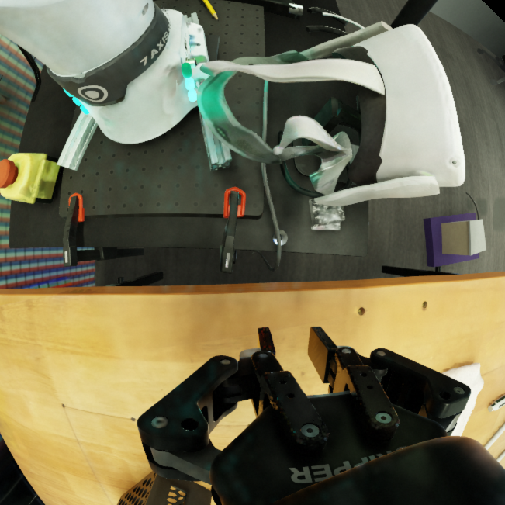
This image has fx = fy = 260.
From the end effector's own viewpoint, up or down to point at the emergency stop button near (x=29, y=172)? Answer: up
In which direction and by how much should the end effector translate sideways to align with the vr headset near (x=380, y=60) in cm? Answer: right 8.6
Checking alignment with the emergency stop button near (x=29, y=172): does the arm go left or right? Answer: left
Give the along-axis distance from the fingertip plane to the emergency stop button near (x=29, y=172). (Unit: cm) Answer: 12.8
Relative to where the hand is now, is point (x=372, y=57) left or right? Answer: right
